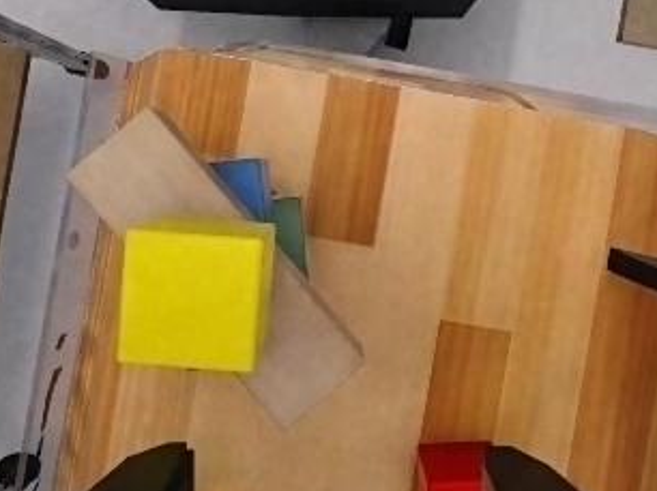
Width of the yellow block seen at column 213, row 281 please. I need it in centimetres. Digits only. 3.3
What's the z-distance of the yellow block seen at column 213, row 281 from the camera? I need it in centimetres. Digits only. 12.4
